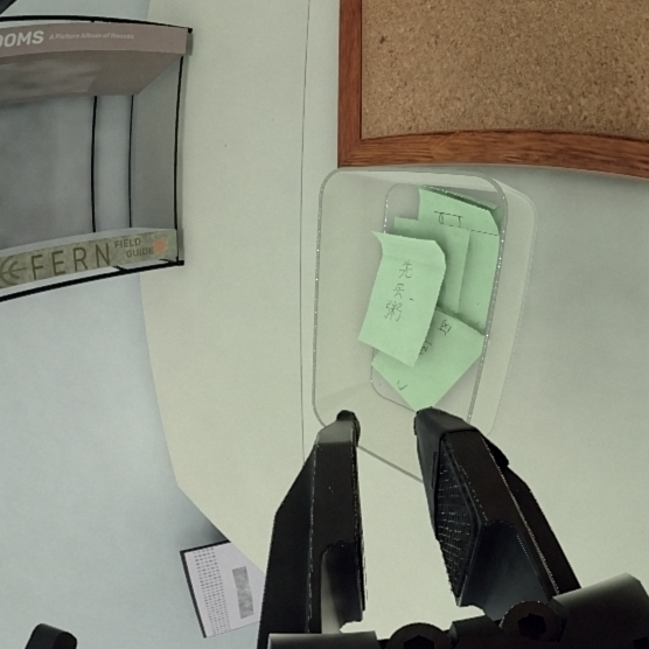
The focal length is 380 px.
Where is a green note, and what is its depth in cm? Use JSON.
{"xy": [388, 314], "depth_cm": 22.7}
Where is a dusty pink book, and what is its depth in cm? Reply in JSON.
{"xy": [92, 67], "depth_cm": 28.7}
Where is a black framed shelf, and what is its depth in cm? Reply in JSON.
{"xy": [152, 197], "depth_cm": 43.9}
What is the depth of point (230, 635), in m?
0.975
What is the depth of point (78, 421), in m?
0.535
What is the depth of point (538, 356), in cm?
18.6
